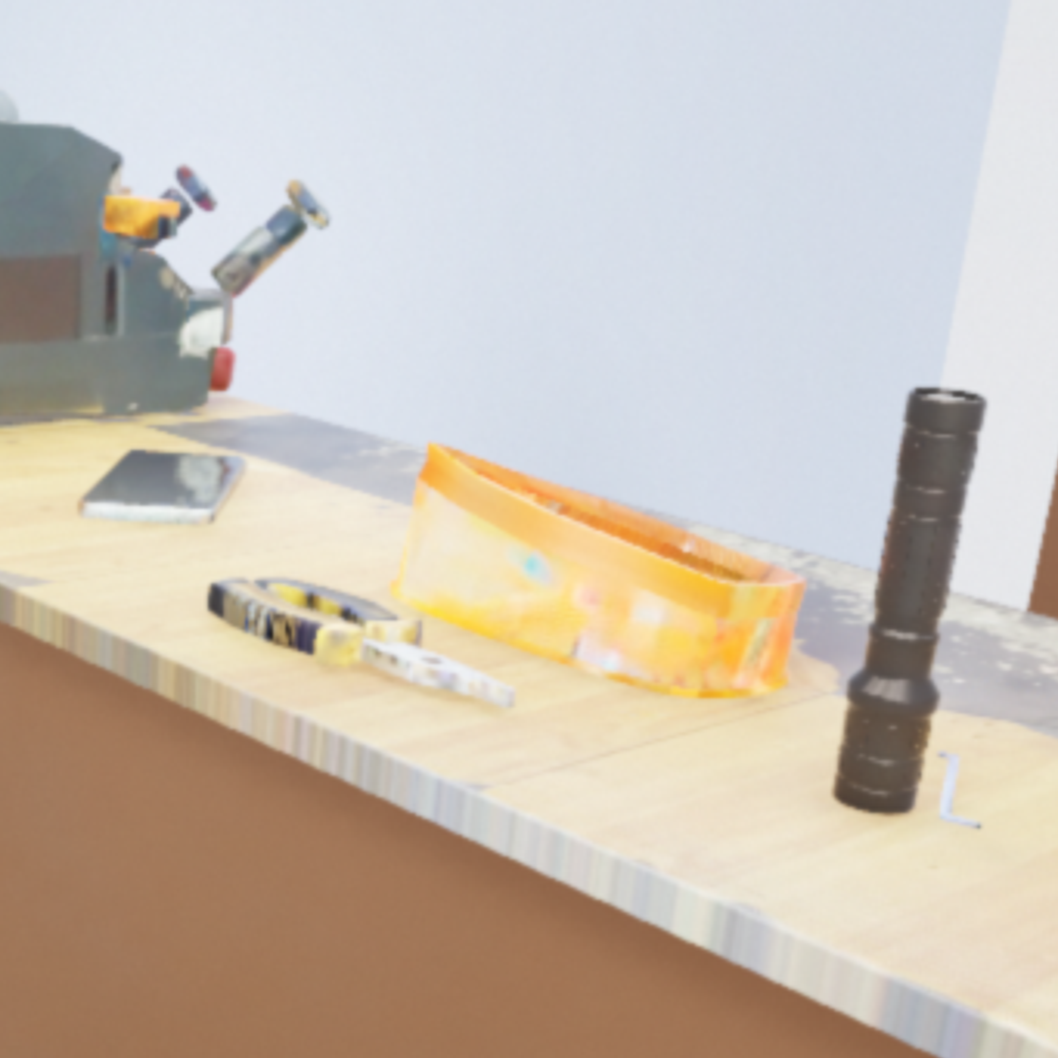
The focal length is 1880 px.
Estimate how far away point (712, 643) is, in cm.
78.5
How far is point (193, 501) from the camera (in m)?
1.037
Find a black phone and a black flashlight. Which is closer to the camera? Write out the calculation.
Black phone: at (200, 501), depth ≈ 103.8 cm
Black flashlight: at (910, 622), depth ≈ 66.0 cm
Comparison: 66.0 < 103.8
Closer: black flashlight
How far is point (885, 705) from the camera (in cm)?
66.7
